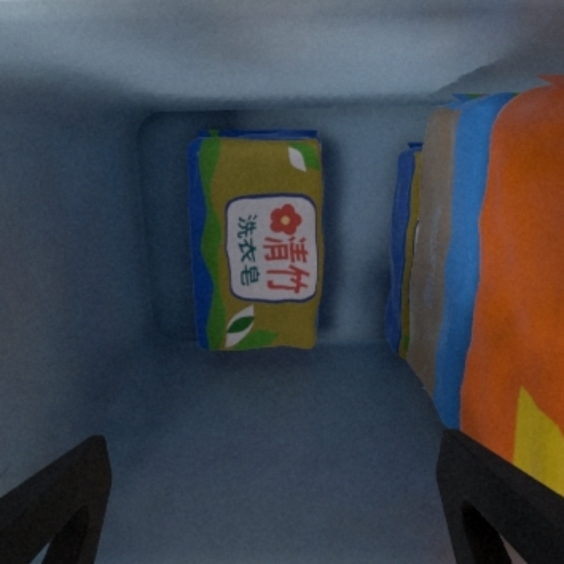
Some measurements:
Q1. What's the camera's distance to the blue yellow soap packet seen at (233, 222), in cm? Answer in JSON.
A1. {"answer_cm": 24.0}

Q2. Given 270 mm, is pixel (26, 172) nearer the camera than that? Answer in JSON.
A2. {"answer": true}

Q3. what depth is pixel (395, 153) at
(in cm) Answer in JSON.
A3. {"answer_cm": 26.4}

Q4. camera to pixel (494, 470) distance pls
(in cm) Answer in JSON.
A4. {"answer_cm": 8.6}

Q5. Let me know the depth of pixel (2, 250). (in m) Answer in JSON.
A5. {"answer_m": 0.147}

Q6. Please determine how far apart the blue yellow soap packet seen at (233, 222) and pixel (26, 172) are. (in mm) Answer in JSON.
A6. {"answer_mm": 100}

